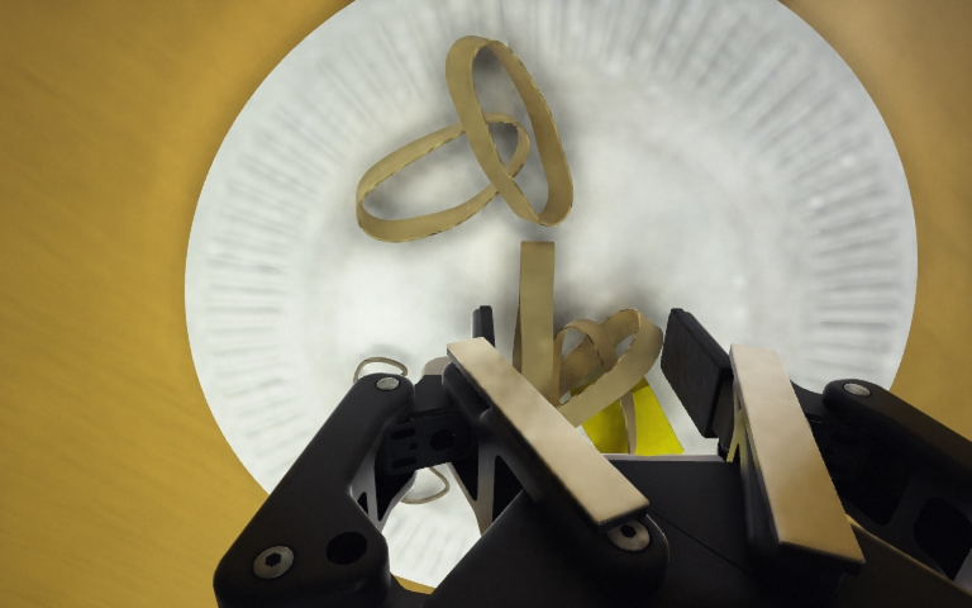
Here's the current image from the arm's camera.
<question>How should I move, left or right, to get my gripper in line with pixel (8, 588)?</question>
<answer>left</answer>
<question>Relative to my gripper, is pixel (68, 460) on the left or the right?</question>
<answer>left</answer>
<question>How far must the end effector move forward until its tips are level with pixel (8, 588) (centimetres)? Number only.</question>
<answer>0.6</answer>
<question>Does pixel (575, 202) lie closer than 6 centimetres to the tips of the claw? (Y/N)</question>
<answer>Y</answer>
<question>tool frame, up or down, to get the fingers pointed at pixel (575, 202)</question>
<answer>up</answer>
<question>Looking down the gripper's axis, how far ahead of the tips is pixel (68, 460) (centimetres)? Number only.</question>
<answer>0.7</answer>
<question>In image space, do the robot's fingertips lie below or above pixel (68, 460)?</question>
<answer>above</answer>
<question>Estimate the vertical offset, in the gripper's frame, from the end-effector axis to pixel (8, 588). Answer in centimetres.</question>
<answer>down 12.5</answer>
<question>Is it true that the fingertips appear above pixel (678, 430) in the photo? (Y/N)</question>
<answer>Y</answer>
